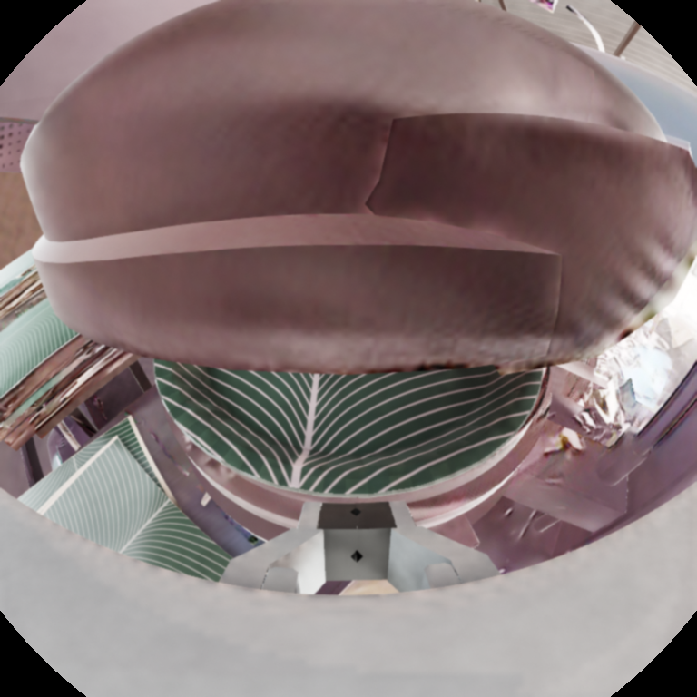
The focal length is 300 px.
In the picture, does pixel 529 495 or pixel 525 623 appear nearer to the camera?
pixel 525 623

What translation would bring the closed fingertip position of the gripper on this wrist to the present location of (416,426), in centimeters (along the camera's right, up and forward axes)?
(3.7, 0.8, 8.5)

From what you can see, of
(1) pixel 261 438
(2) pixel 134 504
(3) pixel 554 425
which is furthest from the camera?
(2) pixel 134 504

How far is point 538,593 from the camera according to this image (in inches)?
0.97

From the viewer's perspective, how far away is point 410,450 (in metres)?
0.146

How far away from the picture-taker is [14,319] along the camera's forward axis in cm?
40.1

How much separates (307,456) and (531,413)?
124 mm

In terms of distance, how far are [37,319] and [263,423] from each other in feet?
2.129

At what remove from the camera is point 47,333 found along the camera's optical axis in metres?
0.350

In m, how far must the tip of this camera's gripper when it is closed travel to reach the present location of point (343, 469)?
0.042

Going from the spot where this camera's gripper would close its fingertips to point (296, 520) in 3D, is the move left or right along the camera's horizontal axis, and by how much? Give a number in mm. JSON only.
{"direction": "left", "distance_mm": 27}

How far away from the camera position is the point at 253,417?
16.7 centimetres

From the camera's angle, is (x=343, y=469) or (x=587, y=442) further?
(x=587, y=442)

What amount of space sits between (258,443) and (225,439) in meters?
0.017

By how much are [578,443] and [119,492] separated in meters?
0.527

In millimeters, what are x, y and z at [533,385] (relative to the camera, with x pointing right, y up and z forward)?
(112, -22, 158)

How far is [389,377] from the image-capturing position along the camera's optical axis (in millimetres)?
194

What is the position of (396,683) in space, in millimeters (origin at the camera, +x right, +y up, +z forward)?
(5, -33, 16)

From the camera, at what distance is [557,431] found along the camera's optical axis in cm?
22.8

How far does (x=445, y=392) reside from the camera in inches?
7.29

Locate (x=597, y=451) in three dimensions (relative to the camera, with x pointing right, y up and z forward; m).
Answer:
(0.237, -0.098, 0.205)

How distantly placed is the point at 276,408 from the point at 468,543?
15.5 cm

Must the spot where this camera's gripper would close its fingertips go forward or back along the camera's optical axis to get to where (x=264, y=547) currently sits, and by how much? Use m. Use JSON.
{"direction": "back", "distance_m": 0.030}

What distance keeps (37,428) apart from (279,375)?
51.9 centimetres

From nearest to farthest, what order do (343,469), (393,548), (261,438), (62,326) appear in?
(393,548) → (343,469) → (261,438) → (62,326)

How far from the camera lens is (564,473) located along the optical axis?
195 mm

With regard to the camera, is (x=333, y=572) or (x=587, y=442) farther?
(x=587, y=442)
